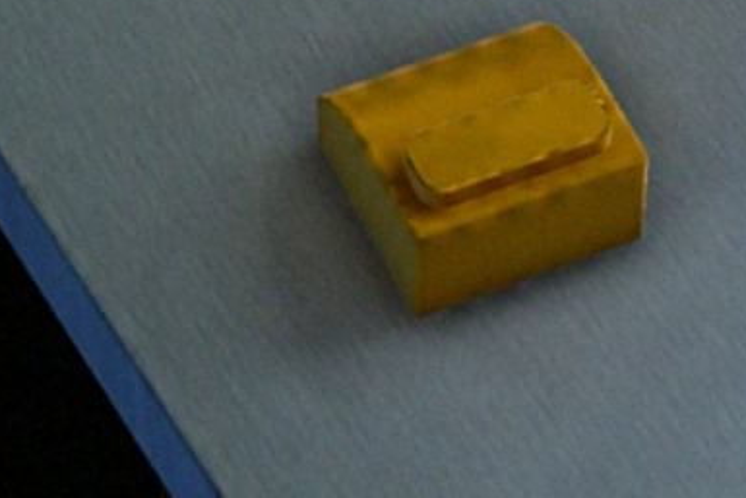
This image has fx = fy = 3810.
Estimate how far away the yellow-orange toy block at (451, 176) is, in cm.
47.0
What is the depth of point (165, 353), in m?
0.461
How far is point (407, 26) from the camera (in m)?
0.493
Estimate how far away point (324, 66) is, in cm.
48.9
